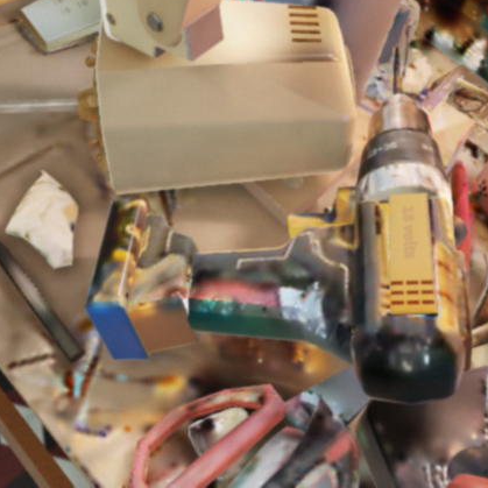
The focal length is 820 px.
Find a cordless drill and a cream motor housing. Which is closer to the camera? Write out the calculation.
Cordless drill: pixel (376, 303), depth ≈ 41.8 cm
Cream motor housing: pixel (283, 104), depth ≈ 49.9 cm
Comparison: 41.8 < 49.9
Answer: cordless drill
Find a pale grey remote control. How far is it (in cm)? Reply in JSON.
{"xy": [58, 25], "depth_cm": 64.9}
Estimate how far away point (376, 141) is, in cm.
49.7
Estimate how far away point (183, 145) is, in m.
0.51
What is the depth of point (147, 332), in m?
0.46
